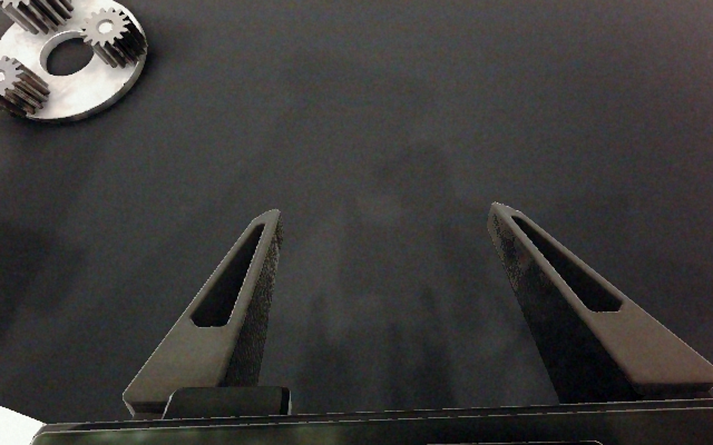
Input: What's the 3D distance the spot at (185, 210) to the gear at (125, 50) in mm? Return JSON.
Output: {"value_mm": 156}
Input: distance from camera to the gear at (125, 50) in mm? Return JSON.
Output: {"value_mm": 302}
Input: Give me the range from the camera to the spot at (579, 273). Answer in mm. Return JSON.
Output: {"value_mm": 89}
